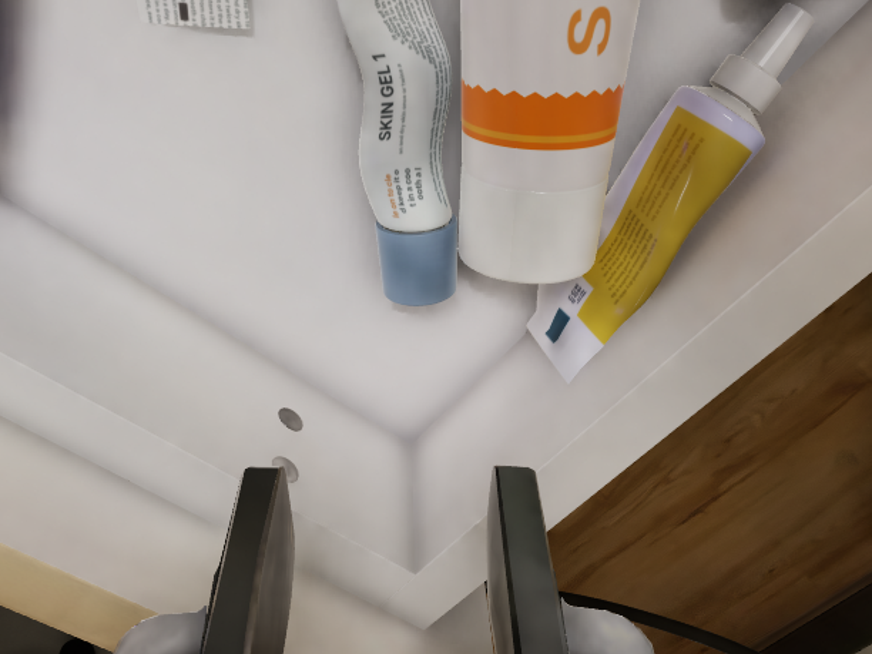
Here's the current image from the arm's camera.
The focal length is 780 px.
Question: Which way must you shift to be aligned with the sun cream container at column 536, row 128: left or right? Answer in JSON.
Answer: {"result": "right"}

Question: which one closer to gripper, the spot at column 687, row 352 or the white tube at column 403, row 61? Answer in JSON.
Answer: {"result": "spot at column 687, row 352"}

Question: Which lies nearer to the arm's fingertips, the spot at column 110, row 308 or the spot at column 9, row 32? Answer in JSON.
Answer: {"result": "spot at column 110, row 308"}

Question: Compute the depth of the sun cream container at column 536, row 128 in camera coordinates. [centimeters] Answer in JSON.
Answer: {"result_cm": 15.9}

